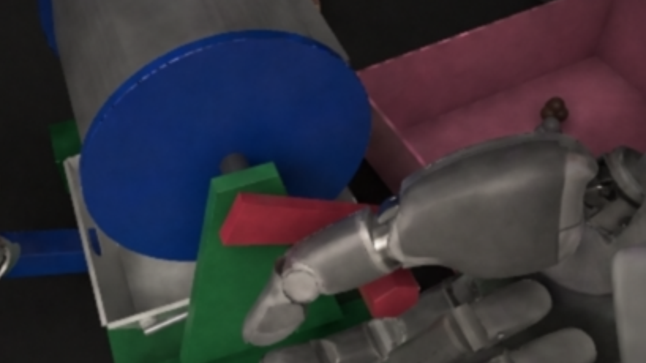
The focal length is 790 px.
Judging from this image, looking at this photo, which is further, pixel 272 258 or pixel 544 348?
pixel 272 258

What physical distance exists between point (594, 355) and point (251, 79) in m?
0.14

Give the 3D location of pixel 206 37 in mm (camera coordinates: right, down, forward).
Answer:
(-37, -46, 252)

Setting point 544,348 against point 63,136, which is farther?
point 63,136

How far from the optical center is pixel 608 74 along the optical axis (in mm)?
495

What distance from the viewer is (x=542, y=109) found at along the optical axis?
464 mm

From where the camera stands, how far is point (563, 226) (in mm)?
234

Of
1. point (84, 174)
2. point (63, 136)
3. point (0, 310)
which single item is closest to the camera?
point (84, 174)

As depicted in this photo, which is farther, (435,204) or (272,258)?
(272,258)

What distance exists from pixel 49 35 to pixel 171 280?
5.12 inches

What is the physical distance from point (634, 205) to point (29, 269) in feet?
0.84

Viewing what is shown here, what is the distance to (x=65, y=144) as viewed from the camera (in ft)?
1.39

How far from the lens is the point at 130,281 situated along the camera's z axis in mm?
388

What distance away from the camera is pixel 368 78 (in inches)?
16.69

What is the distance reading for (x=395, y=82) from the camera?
436mm

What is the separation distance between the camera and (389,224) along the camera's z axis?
0.817ft

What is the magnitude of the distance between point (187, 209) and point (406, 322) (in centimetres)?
9.6

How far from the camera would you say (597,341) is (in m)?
0.25

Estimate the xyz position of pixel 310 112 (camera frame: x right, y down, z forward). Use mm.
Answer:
(-5, -24, 280)

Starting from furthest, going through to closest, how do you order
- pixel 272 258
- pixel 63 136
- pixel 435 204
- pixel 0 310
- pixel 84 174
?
pixel 63 136, pixel 0 310, pixel 272 258, pixel 84 174, pixel 435 204

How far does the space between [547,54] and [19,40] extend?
0.34 meters

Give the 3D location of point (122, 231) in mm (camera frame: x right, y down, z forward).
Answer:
(-74, 18, 288)

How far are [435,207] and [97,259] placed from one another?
188 millimetres
